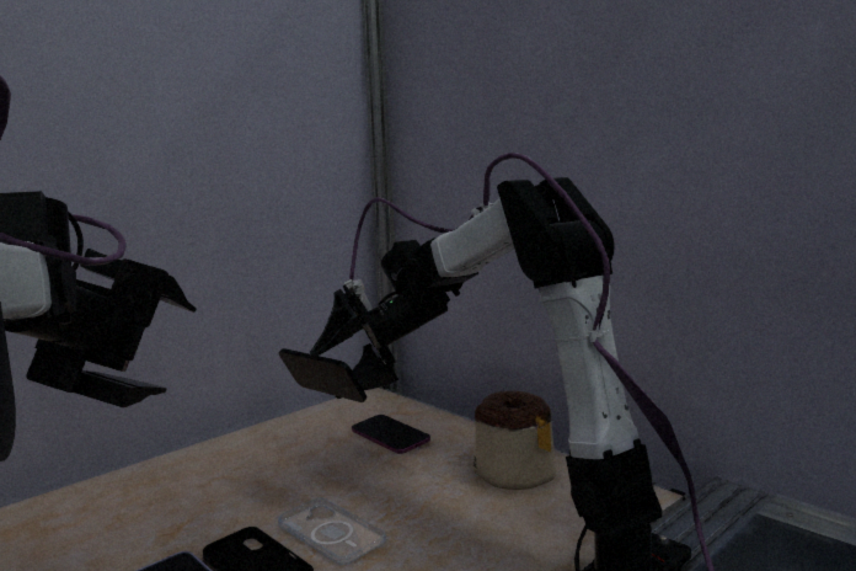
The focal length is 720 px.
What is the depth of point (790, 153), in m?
0.919
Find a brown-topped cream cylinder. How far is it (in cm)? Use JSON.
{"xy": [507, 428], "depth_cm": 102.7}
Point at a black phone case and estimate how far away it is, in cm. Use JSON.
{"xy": [260, 570], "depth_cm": 86.6}
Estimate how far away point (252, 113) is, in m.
1.255
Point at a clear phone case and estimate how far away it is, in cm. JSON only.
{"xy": [346, 539], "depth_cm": 92.8}
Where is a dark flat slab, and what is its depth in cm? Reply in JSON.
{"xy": [337, 384], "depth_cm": 98.2}
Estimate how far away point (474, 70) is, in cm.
125.8
